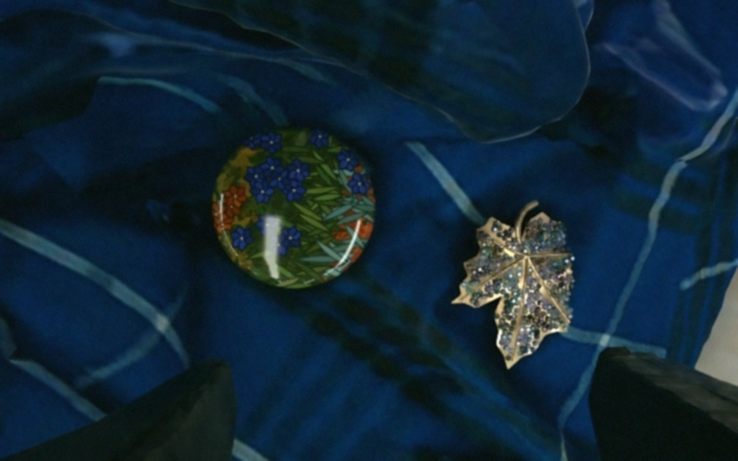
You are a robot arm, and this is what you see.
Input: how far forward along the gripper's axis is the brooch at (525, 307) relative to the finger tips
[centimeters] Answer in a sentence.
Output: The remaining forward travel before the fingers are even with the brooch at (525, 307) is 7.3 centimeters.
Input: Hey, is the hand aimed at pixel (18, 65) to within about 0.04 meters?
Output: nope
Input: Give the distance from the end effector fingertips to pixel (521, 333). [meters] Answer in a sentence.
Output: Pixel (521, 333) is located 0.111 meters from the end effector's fingertips.
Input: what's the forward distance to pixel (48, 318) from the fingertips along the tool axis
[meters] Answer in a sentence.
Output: For the fingertips to be even with pixel (48, 318), the arm must advance 0.052 meters.
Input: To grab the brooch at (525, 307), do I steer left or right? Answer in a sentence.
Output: Relative to the gripper, the brooch at (525, 307) is on the right.
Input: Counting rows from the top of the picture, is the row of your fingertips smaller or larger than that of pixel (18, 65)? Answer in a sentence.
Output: The row number is larger for the fingertips.
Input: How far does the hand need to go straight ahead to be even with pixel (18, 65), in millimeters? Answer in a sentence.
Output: Looking down the gripper's axis, the fingertips are behind pixel (18, 65) by 72 millimeters.
